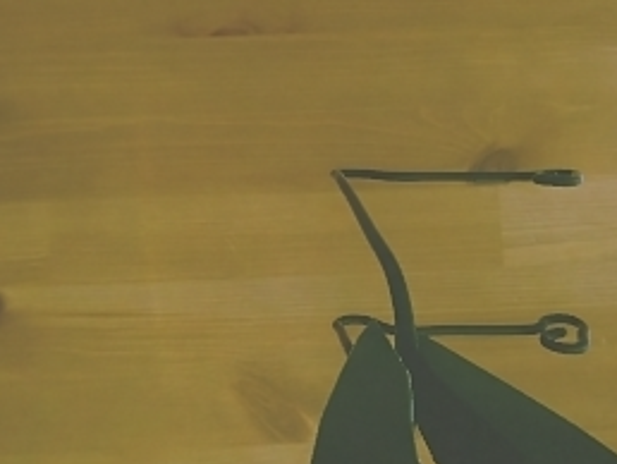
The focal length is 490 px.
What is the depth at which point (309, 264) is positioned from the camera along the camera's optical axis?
0.970 ft

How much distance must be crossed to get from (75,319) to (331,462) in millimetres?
248

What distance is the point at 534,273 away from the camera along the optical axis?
309 mm

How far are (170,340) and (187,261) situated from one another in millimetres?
46

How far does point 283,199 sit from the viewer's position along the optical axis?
0.29m

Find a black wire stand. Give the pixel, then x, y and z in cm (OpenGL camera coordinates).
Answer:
(398, 295), at (2.1, -1.2, -13.1)

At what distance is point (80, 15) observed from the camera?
0.25 meters

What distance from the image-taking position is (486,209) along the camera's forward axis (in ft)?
0.98

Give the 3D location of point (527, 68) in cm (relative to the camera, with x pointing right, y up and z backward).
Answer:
(12.5, 10.0, -28.4)

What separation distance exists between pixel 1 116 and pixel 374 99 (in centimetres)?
21.9

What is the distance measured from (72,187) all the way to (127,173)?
0.03 metres

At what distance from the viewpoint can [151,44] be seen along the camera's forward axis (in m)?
0.26

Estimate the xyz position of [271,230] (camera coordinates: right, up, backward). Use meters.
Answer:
(-0.024, 0.006, -0.290)

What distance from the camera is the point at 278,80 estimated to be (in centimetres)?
27.2

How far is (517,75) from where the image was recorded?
28.5 cm
